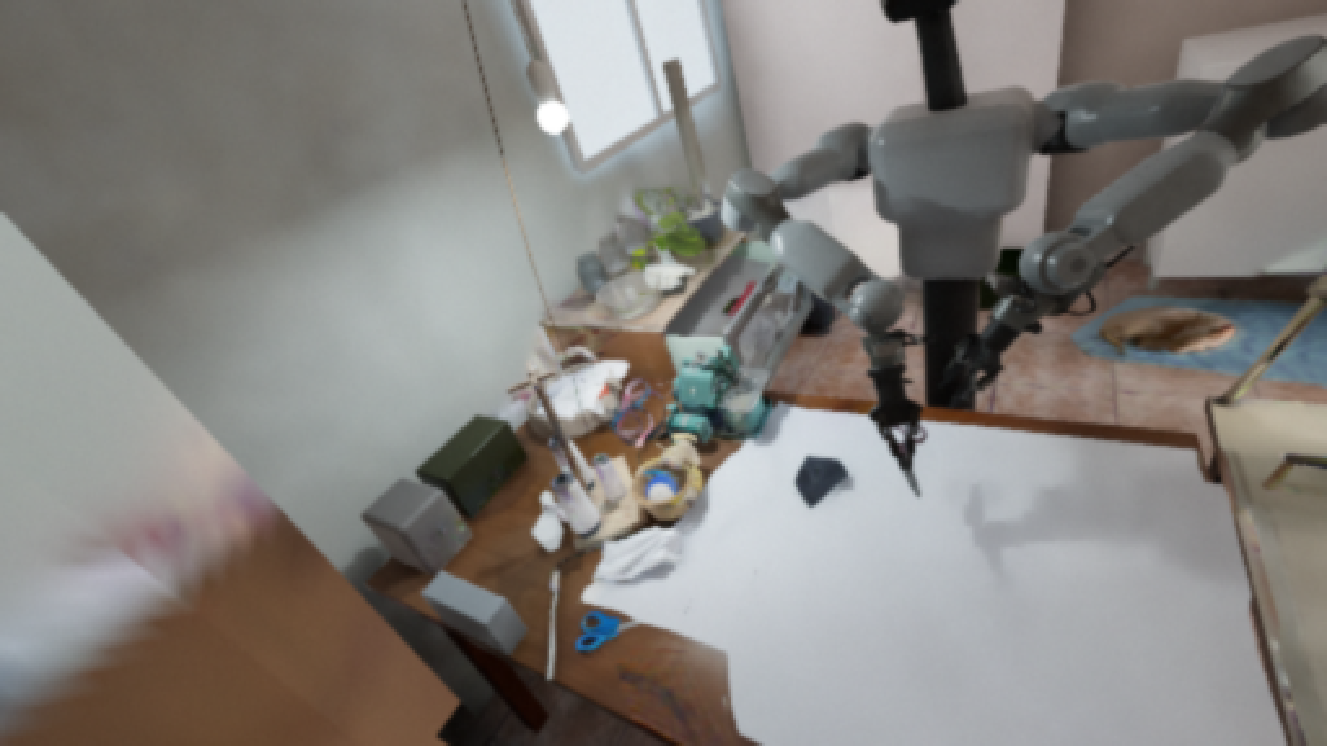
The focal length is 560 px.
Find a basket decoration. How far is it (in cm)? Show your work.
Pixel: (688, 470)
Endpoints: (645, 507), (697, 455)
Apparent size = √((697 - 645)² + (507 - 455)²) = 74 px
Physical size ≈ 16.7 cm
Depth = focal length · physical size / apparent size = 560 · 16.7 / 74 = 126.4 cm
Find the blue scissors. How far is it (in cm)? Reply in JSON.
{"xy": [610, 630], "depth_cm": 108.2}
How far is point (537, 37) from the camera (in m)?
1.811
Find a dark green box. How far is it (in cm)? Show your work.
Pixel: (483, 452)
Endpoints: (451, 437), (500, 486)
Apparent size = √((500 - 451)² + (486 - 437)²) = 69 px
Physical size ≈ 18.8 cm
Depth = focal length · physical size / apparent size = 560 · 18.8 / 69 = 152.6 cm
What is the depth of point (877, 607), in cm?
98.1
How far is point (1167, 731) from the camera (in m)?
0.738
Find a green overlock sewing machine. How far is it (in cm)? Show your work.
Pixel: (719, 402)
Endpoints: (714, 357), (714, 439)
Apparent size = 439 - 357 = 82 px
Physical size ≈ 21.3 cm
Depth = focal length · physical size / apparent size = 560 · 21.3 / 82 = 145.5 cm
